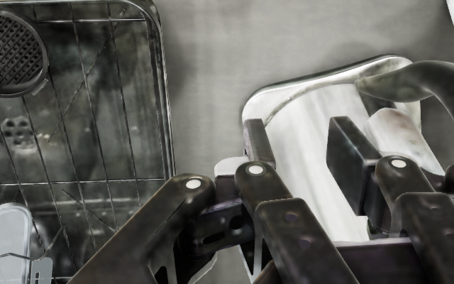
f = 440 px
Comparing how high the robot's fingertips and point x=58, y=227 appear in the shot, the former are higher.
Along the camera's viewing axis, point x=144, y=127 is 41.5 cm out.
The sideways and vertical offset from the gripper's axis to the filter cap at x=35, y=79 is 16.3 cm to the left and 3.1 cm down.
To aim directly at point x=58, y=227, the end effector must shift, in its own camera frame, down.
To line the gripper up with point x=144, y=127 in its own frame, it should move 9.0 cm to the left and 9.5 cm down.
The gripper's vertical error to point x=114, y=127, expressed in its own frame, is 9.5 cm down.
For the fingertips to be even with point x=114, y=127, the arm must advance 23.1 cm.
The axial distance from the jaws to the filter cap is 18.1 cm.
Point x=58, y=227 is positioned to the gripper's left.
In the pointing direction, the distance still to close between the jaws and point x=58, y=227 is 25.1 cm.
